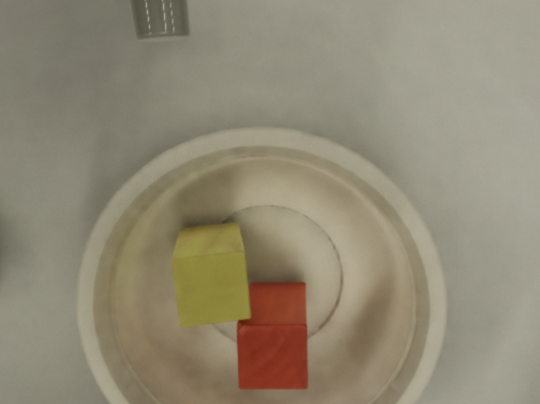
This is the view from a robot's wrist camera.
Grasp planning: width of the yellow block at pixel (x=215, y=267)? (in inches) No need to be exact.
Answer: 1
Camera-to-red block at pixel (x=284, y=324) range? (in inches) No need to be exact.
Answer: 9
